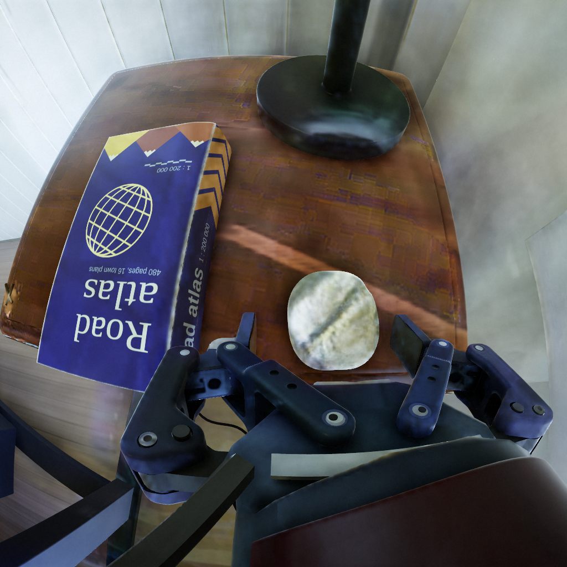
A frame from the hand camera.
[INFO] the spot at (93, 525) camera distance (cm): 30.5
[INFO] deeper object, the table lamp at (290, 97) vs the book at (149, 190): table lamp
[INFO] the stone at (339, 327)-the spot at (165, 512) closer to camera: stone at (339, 327)
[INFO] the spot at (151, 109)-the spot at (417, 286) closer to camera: spot at (417, 286)
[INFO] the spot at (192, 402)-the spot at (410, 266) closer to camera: spot at (192, 402)
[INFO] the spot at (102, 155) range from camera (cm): 18.8
